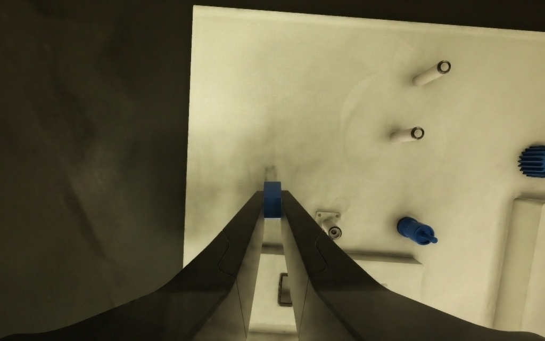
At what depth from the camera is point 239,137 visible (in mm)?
120

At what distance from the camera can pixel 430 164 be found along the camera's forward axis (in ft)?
0.40

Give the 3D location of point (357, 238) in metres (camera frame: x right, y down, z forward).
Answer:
(0.061, 0.049, 0.125)

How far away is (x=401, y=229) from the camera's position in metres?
0.12

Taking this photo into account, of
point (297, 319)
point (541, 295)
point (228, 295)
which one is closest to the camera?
point (228, 295)

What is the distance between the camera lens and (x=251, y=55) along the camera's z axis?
117mm

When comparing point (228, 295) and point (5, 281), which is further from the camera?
point (5, 281)

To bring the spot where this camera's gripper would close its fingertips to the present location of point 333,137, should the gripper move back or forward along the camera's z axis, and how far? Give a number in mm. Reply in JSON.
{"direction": "forward", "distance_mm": 26}

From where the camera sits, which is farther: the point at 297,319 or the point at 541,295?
the point at 541,295

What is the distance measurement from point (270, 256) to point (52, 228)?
0.542 ft

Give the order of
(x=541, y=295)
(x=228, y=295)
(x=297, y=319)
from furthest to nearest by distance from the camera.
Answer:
(x=541, y=295), (x=297, y=319), (x=228, y=295)

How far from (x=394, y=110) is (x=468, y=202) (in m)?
0.09

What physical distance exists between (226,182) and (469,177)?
0.17 meters

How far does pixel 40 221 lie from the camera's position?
0.13 m

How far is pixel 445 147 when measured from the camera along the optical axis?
0.12m

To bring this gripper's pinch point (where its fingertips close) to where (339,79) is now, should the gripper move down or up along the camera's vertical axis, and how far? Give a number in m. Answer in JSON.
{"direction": "up", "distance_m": 0.077}

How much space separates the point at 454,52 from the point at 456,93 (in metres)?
0.03

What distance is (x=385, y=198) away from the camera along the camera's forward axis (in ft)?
0.40

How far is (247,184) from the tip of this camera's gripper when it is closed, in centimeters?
3.4

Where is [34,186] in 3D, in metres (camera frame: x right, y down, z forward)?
(-0.176, 0.012, 0.128)

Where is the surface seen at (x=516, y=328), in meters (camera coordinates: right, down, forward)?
(0.165, 0.107, 0.117)

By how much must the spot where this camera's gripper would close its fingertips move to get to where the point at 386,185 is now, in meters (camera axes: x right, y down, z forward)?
(0.081, -0.005, 0.029)

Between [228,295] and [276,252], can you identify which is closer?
[228,295]

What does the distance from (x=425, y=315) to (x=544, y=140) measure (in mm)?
194

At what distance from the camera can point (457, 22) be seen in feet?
0.40

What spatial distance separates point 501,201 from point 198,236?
0.22 meters

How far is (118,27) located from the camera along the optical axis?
121mm
